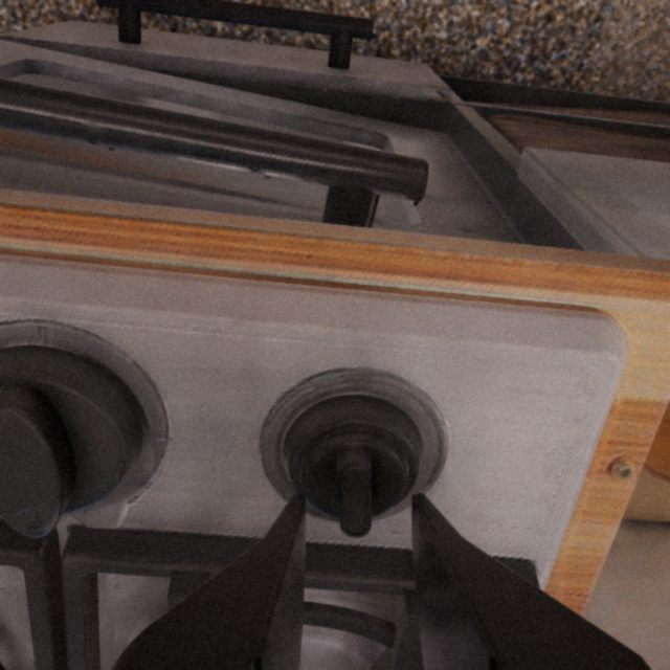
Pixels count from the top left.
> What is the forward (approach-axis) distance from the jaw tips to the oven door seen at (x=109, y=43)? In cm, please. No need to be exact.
36 centimetres
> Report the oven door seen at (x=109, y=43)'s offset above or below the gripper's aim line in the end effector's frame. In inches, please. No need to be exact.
8 inches up
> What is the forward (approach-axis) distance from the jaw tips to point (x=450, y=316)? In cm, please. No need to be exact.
1 centimetre
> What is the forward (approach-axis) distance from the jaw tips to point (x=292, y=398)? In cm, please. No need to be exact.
1 centimetre
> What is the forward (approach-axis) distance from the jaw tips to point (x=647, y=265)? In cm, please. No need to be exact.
2 centimetres
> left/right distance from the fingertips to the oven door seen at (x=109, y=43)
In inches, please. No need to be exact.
7 inches to the left
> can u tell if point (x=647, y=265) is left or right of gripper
Right
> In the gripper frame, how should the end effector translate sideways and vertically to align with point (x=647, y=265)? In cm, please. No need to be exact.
8 centimetres to the right / 6 centimetres up
